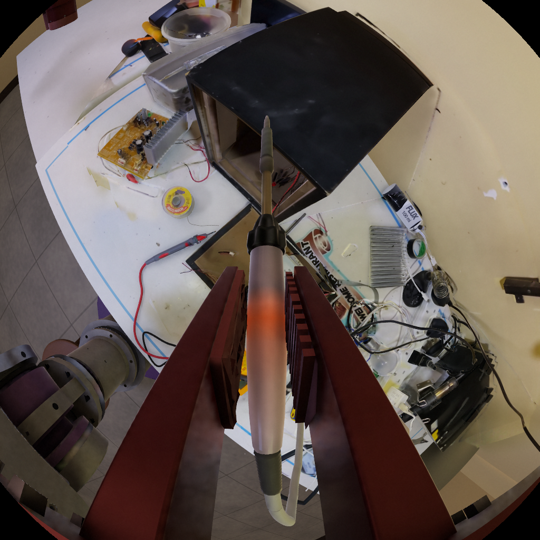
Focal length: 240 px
What's the length of the vector from the spot at column 260, row 407 to the yellow circuit board at pixel column 157, row 132?

0.394 m.

camera to the grey finned heat sink at pixel column 390, row 258 distance pls

0.442 m.

Looking at this photo, what's the depth of the yellow circuit board at pixel column 157, row 132?

0.301 m.

